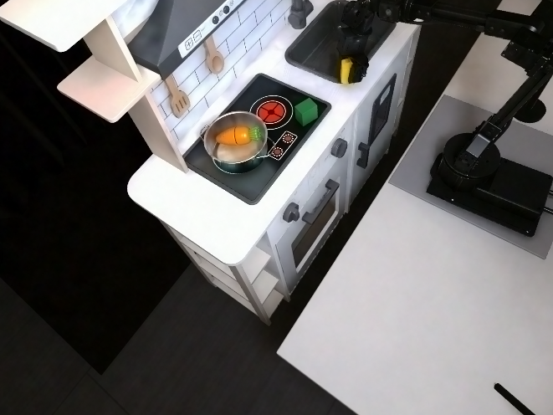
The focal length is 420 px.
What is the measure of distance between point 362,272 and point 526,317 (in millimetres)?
282

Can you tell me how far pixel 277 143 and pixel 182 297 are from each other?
0.672 m

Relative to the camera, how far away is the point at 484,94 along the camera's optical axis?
98.4 cm

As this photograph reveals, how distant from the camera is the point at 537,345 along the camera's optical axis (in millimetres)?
744

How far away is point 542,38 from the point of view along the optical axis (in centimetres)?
53.6

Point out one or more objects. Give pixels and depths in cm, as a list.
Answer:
- oven door (333, 200): 115.8 cm
- wooden slotted spatula (178, 102): 75.2 cm

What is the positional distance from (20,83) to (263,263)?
97.5 cm

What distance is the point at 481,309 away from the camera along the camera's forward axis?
0.778 metres

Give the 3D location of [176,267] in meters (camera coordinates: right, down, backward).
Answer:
(-0.311, 0.182, -1.332)

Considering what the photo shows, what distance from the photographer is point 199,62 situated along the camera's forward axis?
79.6 centimetres

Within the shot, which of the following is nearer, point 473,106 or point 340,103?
point 340,103

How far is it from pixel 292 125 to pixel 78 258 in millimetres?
924

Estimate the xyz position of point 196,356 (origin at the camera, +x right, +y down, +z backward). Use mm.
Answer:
(-225, 408, -1217)

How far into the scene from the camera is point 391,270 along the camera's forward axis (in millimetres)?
824

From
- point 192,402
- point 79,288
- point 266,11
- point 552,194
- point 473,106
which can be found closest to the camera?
point 552,194

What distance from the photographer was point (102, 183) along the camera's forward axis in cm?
150.3

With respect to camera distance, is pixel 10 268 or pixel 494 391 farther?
pixel 10 268

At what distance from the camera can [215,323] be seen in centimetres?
125.1
